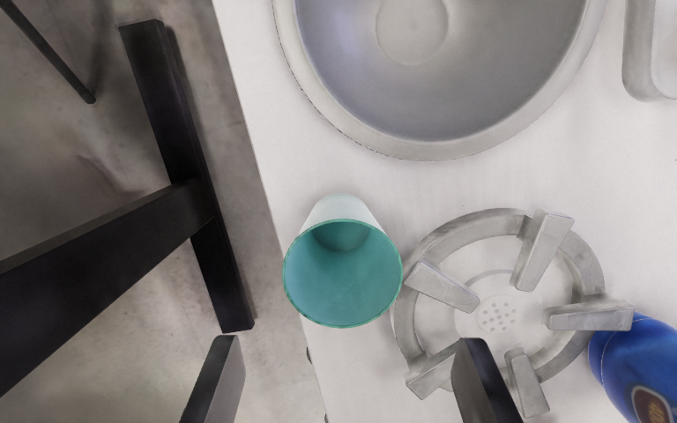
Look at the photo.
Query: How far forward of the tool tip is the teal cup, along the tool axis?
[a] 2.1 inches
[b] 3.0 inches
Result: [a]
Query: How far should the hand move laterally to line up with the teal cup? [inches]
Result: Right by 0.4 inches.
Query: How far forward of the tool tip is pixel (591, 395), along the tool axis?
[a] 2.7 inches
[b] 4.9 inches
Result: [a]
Query: How much approach distance remains between the fingertips and pixel (461, 74)?
[a] 9.6 inches
[b] 6.4 inches
Result: [b]
